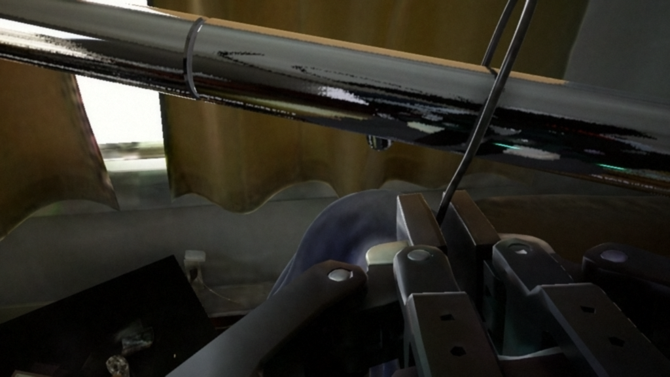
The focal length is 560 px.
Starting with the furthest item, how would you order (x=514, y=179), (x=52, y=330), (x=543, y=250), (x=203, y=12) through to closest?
(x=514, y=179) → (x=52, y=330) → (x=203, y=12) → (x=543, y=250)

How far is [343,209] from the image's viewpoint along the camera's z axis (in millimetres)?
246

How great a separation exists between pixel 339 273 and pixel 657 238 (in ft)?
5.24

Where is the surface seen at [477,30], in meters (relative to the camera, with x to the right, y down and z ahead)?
(0.317, -0.350, 1.247)

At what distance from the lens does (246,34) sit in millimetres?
146

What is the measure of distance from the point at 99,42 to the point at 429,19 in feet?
3.91

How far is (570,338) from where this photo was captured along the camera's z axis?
89mm

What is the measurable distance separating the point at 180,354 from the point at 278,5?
0.89 meters

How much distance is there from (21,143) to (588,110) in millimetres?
1418

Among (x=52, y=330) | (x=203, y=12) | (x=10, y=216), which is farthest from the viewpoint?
(x=52, y=330)

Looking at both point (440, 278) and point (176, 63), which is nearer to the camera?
point (440, 278)

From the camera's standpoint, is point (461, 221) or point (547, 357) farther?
point (461, 221)

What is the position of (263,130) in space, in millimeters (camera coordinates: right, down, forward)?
(-170, -137, 1333)

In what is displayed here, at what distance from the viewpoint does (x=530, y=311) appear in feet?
0.34

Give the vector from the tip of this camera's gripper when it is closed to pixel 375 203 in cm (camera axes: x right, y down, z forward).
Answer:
(-1.2, -0.4, 6.8)

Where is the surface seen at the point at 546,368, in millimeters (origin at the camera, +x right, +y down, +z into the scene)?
(35, 30, 92)

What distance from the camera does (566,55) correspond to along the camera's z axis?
1.32 meters

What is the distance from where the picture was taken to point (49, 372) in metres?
1.37

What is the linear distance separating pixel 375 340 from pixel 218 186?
4.345ft

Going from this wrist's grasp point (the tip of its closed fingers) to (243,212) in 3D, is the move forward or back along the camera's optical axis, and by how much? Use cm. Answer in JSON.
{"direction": "forward", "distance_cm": 127.1}

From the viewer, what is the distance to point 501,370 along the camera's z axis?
81mm

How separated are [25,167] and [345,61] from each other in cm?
141.3

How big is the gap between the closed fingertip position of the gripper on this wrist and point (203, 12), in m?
1.04

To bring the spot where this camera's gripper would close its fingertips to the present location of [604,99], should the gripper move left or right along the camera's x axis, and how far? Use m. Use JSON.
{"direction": "right", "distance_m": 0.034}

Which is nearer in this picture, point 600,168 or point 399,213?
point 600,168

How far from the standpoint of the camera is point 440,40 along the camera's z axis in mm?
1283

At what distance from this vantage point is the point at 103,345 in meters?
1.44
